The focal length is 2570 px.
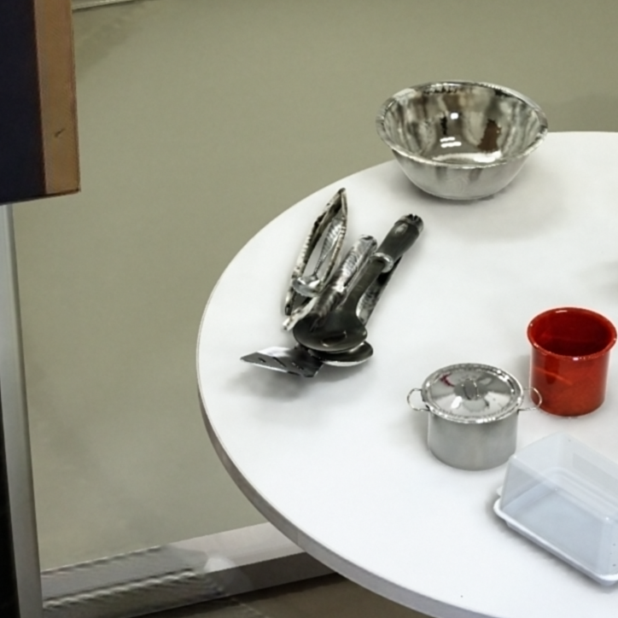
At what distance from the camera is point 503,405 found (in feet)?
8.39

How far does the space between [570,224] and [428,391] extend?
17.92 inches

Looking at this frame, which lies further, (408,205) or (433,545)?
(408,205)

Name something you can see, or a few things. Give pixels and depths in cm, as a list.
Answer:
- small steel pot (483, 455): 256.6 cm
- black kitchen utensils (411, 224): 291.3 cm
- steel bowl (463, 134): 308.1 cm
- red mug (569, 370): 261.4 cm
- clear plastic container (545, 496): 243.7 cm

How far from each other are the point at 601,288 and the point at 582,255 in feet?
0.23

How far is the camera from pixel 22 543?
332.8cm

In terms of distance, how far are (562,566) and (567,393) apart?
0.774ft

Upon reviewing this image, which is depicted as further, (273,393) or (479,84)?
(479,84)

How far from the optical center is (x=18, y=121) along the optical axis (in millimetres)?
2569

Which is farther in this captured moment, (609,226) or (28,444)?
(28,444)

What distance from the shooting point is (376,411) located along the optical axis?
266.1cm

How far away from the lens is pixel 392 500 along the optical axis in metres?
2.54

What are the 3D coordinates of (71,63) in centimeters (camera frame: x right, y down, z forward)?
(-23.6, -24.3, 255.1)

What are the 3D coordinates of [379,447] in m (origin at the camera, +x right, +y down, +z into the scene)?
(0.071, 0.141, 2.611)

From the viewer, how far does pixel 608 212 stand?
297.4 centimetres

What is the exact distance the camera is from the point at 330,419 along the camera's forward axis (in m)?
2.65

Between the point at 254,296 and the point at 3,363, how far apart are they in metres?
0.46

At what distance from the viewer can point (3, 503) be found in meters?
2.83
